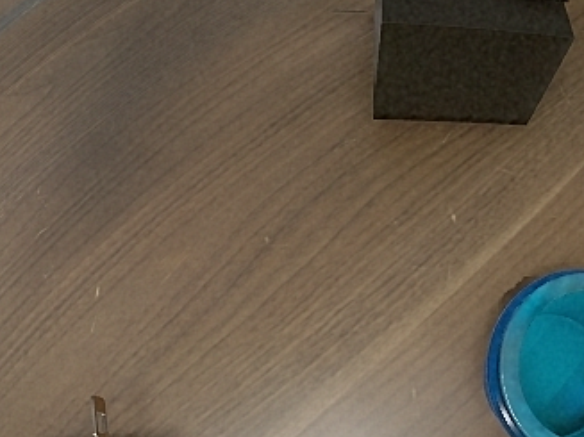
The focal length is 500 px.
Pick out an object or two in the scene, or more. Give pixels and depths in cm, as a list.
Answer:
- blue bowl (568, 352): 20.1 cm
- black box (490, 47): 19.8 cm

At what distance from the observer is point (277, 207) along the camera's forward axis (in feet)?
0.825

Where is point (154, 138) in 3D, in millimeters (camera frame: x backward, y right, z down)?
(-276, -80, -44)

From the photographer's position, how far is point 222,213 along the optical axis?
25.4 cm

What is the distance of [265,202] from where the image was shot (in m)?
0.253

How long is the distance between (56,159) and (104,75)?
0.061 metres

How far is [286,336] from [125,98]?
0.558 feet

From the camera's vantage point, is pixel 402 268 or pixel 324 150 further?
pixel 324 150

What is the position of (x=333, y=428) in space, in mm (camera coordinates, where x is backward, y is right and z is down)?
(-209, 14, 93)

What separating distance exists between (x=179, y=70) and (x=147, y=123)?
1.55 inches

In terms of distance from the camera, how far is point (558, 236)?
228 mm

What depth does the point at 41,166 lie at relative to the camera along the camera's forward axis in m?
0.279

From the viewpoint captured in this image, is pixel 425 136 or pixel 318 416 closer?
pixel 318 416

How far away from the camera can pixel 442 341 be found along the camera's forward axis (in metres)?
0.217

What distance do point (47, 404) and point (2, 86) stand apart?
211 mm

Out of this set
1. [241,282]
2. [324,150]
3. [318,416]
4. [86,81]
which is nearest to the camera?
[318,416]

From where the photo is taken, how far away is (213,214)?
25.4cm

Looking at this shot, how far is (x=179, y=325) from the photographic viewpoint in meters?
0.235
